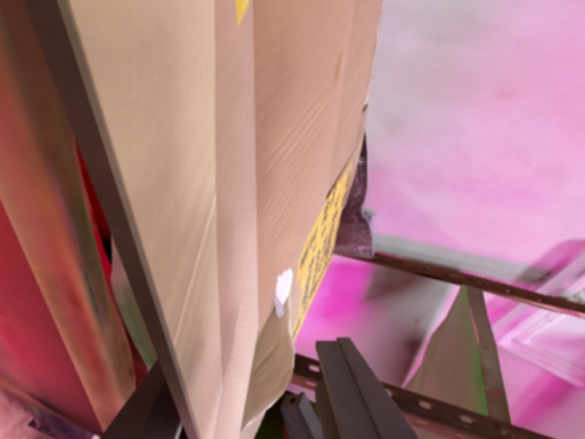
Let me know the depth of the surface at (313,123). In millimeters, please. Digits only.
232
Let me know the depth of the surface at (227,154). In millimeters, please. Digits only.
99
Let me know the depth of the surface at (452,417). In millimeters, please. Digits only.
523
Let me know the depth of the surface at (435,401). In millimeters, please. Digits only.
539
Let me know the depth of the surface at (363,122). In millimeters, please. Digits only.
536
